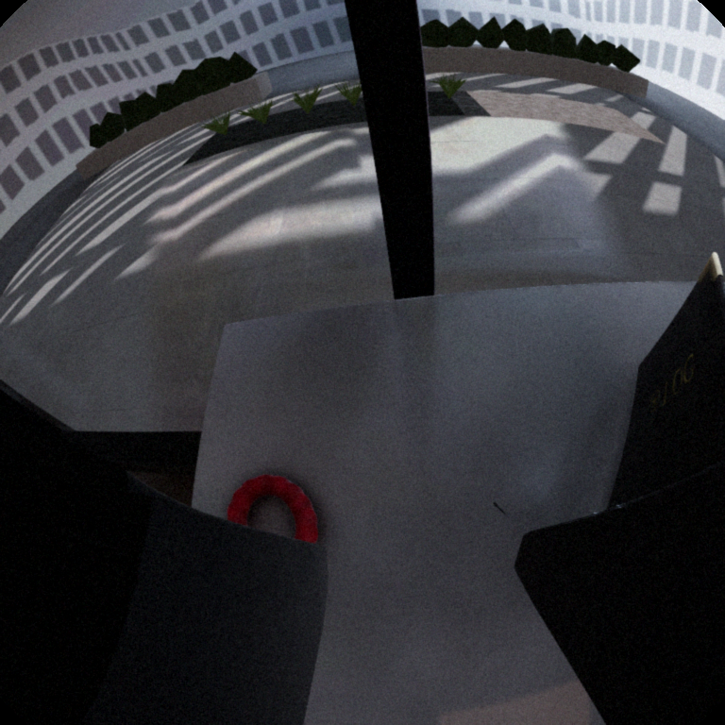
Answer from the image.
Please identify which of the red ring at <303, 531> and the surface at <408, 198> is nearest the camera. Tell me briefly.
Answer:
The red ring at <303, 531>, by the look of it.
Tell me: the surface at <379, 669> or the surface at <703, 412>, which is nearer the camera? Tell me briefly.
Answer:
The surface at <703, 412> is nearer the lens.
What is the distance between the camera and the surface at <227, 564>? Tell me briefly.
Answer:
20 mm or so.
